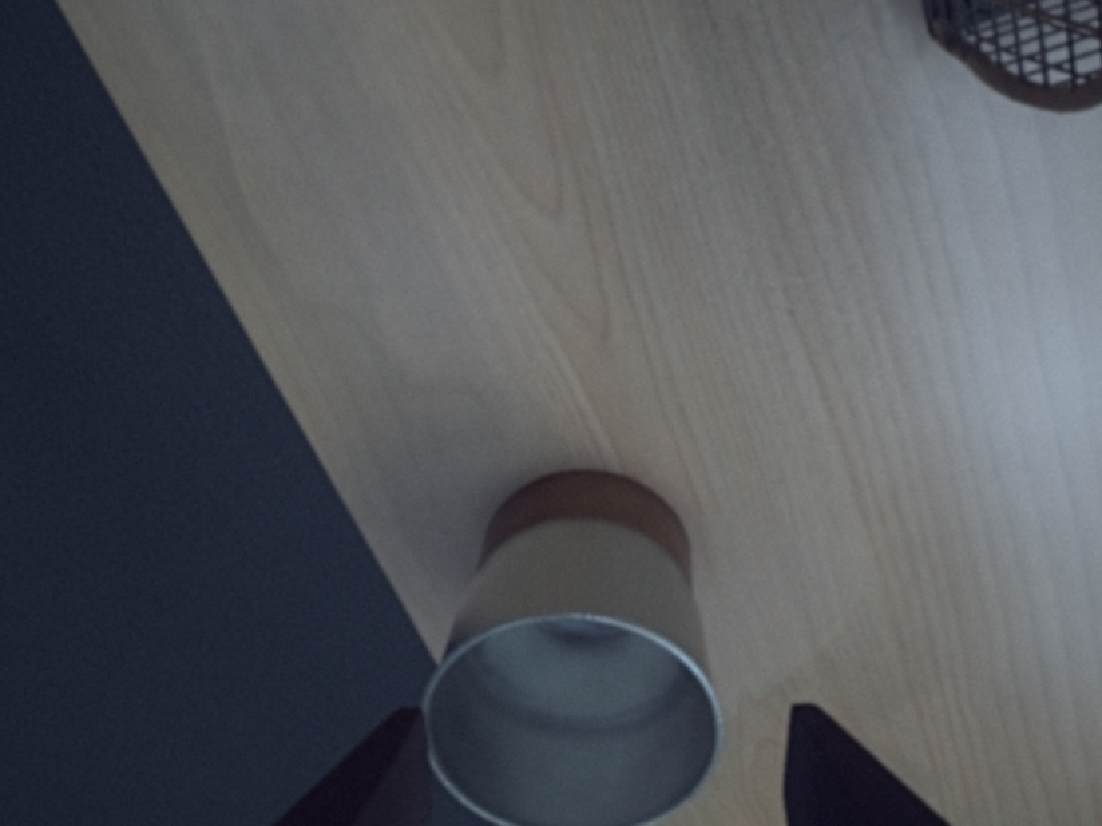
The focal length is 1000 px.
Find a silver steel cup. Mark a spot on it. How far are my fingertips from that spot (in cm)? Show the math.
Where the fingertips would meet: pixel (608, 746), depth ≈ 11.7 cm
Silver steel cup: pixel (531, 715), depth ≈ 31.0 cm
Forward = object depth - fingertip depth = 31.0 - 11.7 = 19.3 cm
Right of the fingertips ≈ -2.8 cm
Down from the fingertips ≈ 4.1 cm
Total distance = √(forward² + right² + down²) = √(19.3² + (-2.8)² + 4.1²) = 19.9 cm
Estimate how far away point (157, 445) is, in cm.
97.5
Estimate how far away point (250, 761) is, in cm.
118.3
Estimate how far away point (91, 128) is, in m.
0.829
